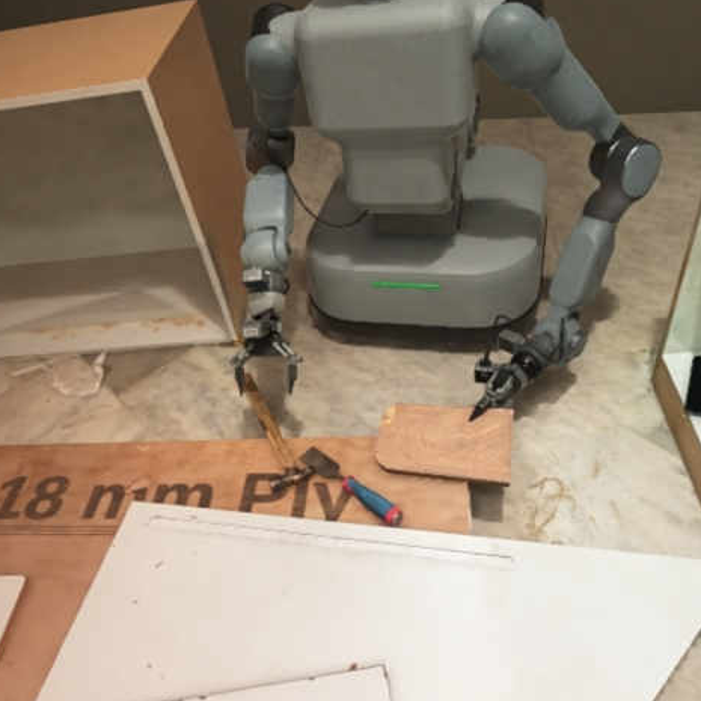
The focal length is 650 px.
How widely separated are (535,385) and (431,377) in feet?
0.787

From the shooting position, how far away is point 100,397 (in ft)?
5.562

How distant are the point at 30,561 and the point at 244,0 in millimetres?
2040

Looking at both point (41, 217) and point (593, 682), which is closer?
point (593, 682)

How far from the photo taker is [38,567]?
1.183 metres

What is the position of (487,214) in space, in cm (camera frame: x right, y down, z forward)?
(32.2, -31.7, 156.9)

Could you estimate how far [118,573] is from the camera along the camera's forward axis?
3.724ft

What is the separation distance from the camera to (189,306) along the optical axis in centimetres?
189.4

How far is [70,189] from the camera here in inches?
78.49

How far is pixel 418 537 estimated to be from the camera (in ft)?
3.631

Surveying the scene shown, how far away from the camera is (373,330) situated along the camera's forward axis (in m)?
1.623

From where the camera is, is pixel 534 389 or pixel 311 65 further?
pixel 534 389

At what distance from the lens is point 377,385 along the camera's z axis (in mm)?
1586

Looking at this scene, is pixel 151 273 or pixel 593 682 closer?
pixel 593 682

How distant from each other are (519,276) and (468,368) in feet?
0.826

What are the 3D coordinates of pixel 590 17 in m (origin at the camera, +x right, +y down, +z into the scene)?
(0.763, -1.057, 2.174)

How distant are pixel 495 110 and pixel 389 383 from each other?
53.26 inches
